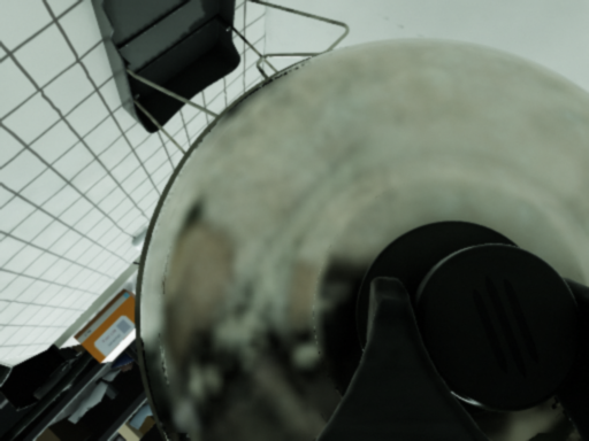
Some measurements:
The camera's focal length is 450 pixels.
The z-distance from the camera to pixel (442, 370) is 9.7 centimetres.
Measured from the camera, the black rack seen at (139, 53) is 41.4 centimetres away.
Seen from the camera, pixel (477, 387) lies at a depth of 9.6 centimetres.
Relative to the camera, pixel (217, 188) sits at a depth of 14.4 centimetres.
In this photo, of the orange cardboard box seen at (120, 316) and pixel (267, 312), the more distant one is the orange cardboard box seen at (120, 316).
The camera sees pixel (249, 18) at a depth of 53.9 centimetres.
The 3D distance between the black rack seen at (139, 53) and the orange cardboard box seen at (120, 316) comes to 66.1 centimetres.
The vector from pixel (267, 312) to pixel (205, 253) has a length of 2.7 centimetres.
